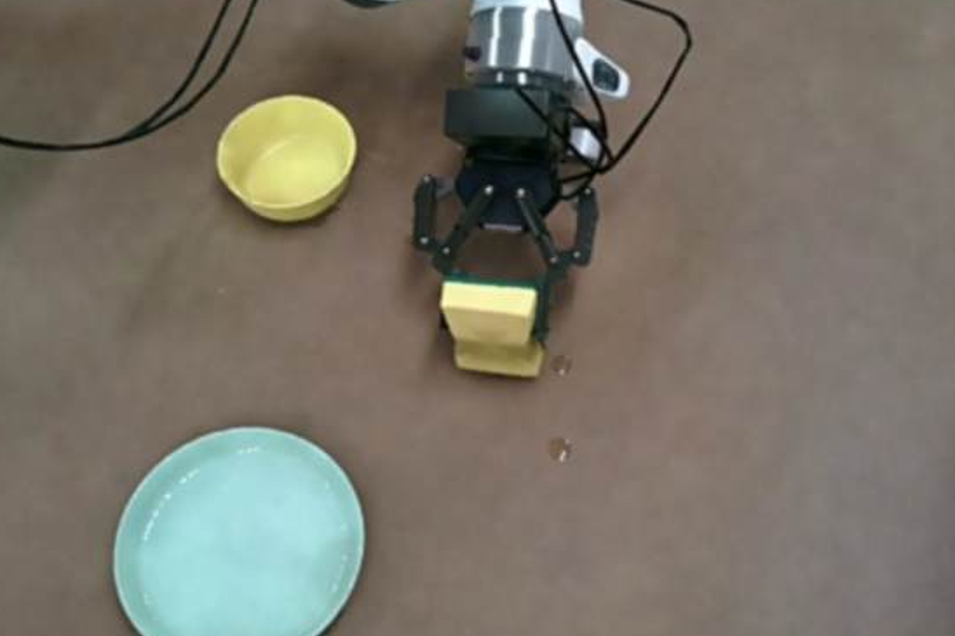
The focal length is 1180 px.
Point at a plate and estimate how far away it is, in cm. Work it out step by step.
Location: (234, 584)
Edges: (156, 466), (320, 630)
Apparent size = sqrt((320 - 156)**2 + (630 - 466)**2) = 232 px
Physical size ~ 18.1 cm
Distance = focal length * physical size / apparent size = 1180 * 18.1 / 232 = 92.1 cm
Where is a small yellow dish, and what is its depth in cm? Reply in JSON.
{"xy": [279, 155], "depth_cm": 106.8}
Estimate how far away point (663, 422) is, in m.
0.93
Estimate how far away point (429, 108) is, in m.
1.09
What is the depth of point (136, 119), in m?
1.10
